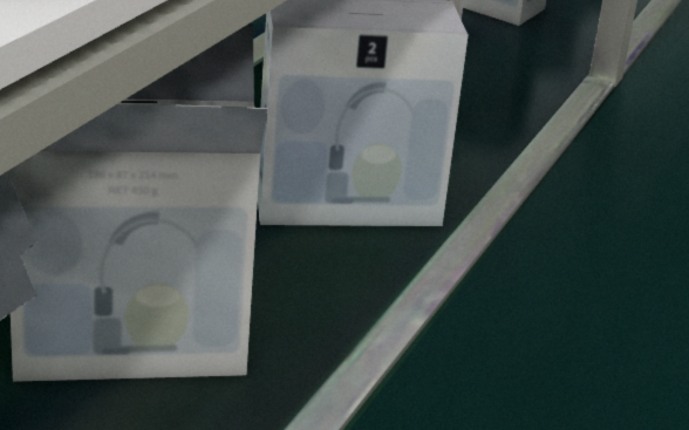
The estimated depth of the white carton at (x=341, y=77) from the camera is 1.3 m.
From the camera, the surface at (x=547, y=70) is more distant than the surface at (x=432, y=67) by 0.5 m.
In this photo, of the surface at (x=322, y=309) and the surface at (x=103, y=240), the one closer to the camera is the surface at (x=103, y=240).
Of the surface at (x=329, y=280) and the surface at (x=681, y=109), the shallower in depth is the surface at (x=329, y=280).
